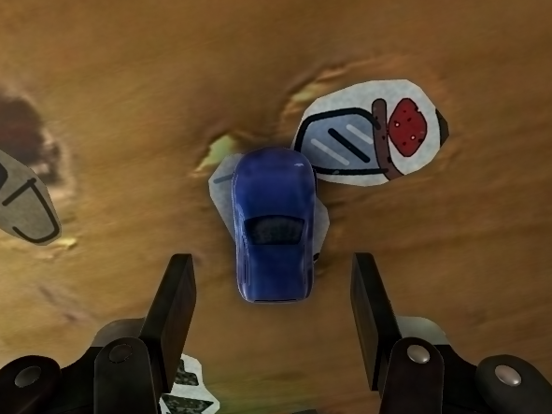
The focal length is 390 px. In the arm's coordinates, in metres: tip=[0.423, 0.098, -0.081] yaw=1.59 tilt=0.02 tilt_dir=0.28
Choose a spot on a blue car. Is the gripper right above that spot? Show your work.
Blue car: pixel (266, 224)
Where the gripper would land: (273, 258)
Gap right in the picture ≈ -0.003 m
Gap up in the picture ≈ 0.012 m
Picture right, in the arm's axes = (cos(yaw), sin(yaw)) = (cos(1.59), sin(1.59)) = (-0.019, 1.000)
Picture up, in the arm's axes = (-sin(yaw), cos(yaw)) = (-1.000, -0.019)
Move = gap right × picture right + gap up × picture up = -0.003 × (-0.019, 1.000) + 0.012 × (-1.000, -0.019) = (-0.012, -0.003) m
Goal = tip + move = (0.423, 0.098) + (-0.012, -0.003) = (0.411, 0.095) m
Distance to move = √((-0.012)² + (-0.003)²) = 0.012 m
Lined up (within 0.02 m)? 0.012 < 0.02, so yes
